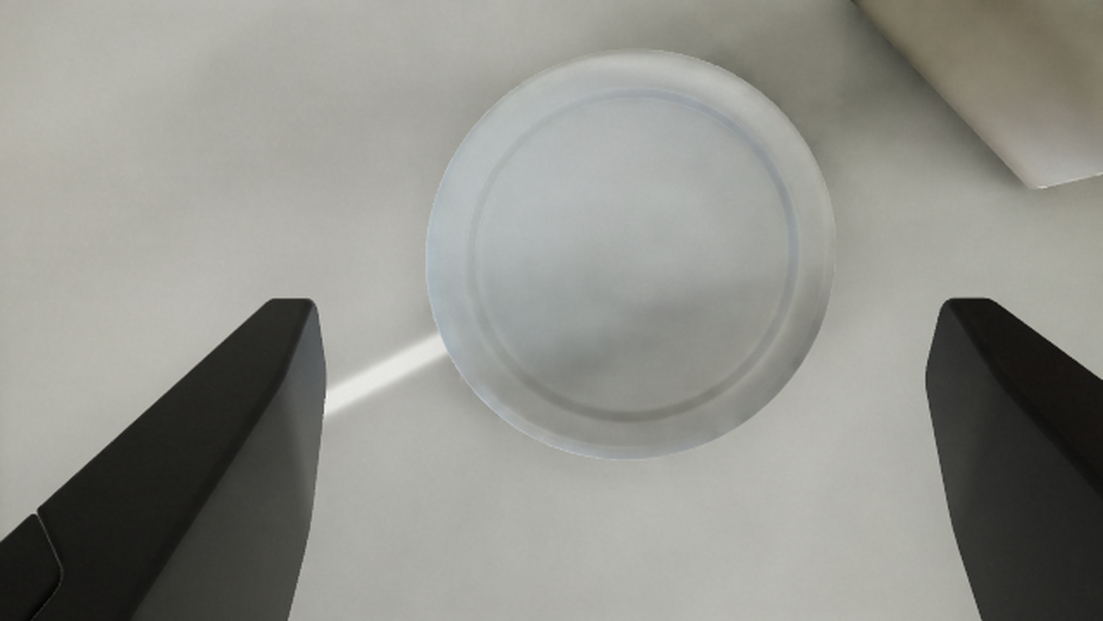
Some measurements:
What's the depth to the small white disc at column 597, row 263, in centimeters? About 12.3 cm
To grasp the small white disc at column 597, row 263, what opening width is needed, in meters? About 0.041 m
